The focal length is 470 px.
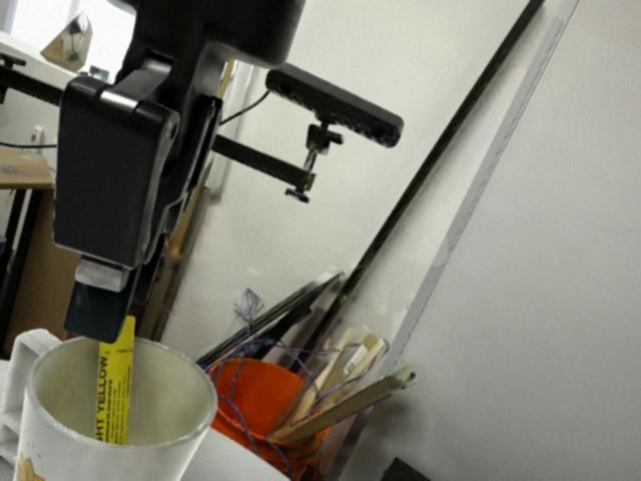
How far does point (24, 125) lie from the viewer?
179.1 cm

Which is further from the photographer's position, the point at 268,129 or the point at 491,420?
the point at 268,129

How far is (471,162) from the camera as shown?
44.57 inches

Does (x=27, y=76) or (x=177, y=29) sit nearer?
(x=177, y=29)

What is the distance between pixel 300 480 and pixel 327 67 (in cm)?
116.9

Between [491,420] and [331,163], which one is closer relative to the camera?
[491,420]

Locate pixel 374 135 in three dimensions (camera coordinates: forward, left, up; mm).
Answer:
(560, -64, 124)

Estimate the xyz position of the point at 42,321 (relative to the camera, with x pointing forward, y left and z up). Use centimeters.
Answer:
(136.4, 80.4, -23.3)

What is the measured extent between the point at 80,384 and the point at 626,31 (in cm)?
88.3

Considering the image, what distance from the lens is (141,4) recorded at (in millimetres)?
149

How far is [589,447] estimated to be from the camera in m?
0.794

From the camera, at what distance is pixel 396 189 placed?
1.211 metres

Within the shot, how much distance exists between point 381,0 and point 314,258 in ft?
2.268

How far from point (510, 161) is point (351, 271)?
0.560 meters

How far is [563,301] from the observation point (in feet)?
2.624

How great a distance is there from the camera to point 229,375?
119.7cm

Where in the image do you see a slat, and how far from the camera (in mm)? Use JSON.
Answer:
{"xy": [358, 401], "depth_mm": 871}

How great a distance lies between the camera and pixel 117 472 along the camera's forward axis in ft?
0.692
